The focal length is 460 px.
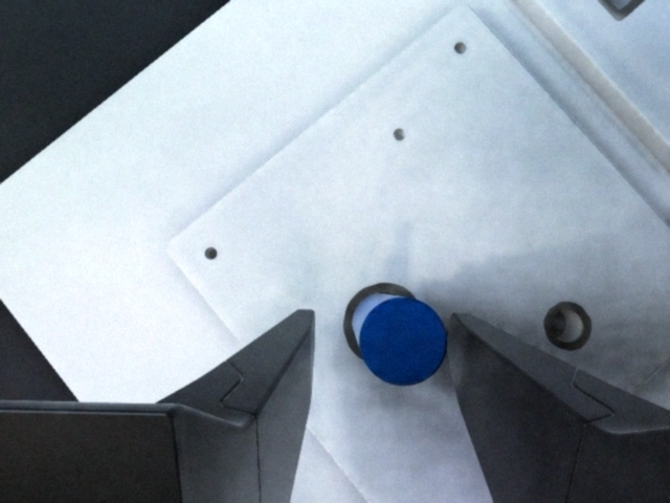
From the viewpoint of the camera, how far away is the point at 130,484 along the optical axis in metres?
0.037

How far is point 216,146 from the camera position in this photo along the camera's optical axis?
0.137 metres

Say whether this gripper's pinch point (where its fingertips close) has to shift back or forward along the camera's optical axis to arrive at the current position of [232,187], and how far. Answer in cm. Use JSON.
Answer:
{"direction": "forward", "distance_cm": 2.5}

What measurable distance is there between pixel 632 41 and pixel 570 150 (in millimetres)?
36

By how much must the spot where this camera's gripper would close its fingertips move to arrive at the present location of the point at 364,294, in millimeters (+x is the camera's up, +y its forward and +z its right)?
(8, 14, -3)

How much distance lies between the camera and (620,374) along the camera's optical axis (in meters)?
0.122

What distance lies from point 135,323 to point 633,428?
0.122 m

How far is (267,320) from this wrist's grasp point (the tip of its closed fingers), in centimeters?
3.2

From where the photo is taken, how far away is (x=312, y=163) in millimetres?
128

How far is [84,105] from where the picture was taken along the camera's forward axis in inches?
5.72

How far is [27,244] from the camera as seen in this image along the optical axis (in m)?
0.136

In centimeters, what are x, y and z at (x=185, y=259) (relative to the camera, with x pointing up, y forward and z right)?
(-0.2, 12.6, -4.1)

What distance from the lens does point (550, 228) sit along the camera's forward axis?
0.125m

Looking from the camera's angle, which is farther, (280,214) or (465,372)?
(280,214)

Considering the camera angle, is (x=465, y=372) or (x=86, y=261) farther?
(x=86, y=261)

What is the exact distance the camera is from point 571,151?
0.127 meters

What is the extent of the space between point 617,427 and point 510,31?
0.121 metres

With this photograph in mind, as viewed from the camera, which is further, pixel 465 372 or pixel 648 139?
pixel 648 139

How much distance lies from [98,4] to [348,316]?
127 millimetres

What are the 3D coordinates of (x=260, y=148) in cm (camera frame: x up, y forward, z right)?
(3.1, 13.7, -2.2)

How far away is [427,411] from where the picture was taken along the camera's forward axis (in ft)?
0.401

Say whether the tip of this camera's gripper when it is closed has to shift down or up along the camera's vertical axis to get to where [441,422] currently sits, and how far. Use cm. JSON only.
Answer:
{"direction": "down", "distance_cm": 2.6}

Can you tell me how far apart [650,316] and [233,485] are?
12.0cm

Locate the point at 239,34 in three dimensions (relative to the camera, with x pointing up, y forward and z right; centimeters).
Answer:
(6.6, 14.0, -2.9)
